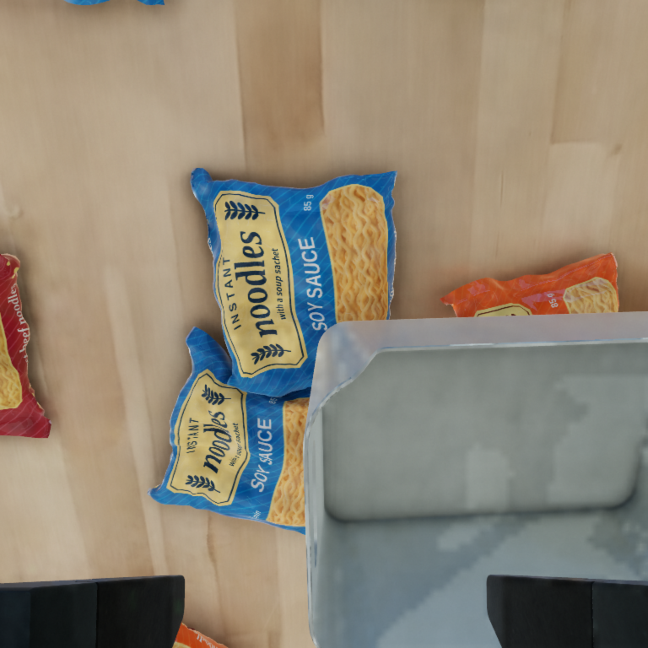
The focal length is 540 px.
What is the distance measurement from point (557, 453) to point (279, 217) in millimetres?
199

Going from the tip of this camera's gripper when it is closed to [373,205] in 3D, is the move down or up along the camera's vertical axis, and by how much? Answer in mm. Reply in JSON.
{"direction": "up", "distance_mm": 138}

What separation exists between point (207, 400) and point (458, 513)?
162 mm

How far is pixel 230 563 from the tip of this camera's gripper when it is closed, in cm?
30.3

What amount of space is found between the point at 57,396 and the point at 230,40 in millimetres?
247

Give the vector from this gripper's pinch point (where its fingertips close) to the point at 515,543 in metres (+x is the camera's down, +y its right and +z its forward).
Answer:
(0.045, 0.098, 0.140)

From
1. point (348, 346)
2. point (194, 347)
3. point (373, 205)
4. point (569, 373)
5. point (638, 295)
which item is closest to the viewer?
point (348, 346)

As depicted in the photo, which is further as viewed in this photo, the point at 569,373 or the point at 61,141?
the point at 61,141

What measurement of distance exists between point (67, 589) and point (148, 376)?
28.1 cm

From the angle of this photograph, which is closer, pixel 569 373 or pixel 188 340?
pixel 569 373

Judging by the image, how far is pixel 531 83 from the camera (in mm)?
322

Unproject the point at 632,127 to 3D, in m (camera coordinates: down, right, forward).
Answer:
(-0.122, 0.191, 0.337)

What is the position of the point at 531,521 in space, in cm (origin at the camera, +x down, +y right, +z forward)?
(11.0, 11.5, 30.1)

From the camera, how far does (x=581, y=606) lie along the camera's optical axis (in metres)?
0.101

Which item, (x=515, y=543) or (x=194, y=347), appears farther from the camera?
(x=194, y=347)

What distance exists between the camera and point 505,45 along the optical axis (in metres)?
0.314

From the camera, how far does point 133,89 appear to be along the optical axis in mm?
303

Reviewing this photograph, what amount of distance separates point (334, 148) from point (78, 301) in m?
0.185

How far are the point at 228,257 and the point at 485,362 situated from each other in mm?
151

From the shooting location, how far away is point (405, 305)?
14.22 inches

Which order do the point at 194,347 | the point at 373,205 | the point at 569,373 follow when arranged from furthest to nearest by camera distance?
the point at 194,347
the point at 373,205
the point at 569,373

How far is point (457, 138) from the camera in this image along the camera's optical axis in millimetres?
329

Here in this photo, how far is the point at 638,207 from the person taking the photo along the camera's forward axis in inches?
13.95

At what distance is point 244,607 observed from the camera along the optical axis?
0.434 metres

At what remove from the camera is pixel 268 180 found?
32.6 centimetres

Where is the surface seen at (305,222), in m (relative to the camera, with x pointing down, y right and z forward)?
(-0.056, -0.010, 0.298)

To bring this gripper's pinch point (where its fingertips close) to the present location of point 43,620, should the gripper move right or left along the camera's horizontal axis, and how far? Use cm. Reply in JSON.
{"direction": "left", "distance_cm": 4.7}
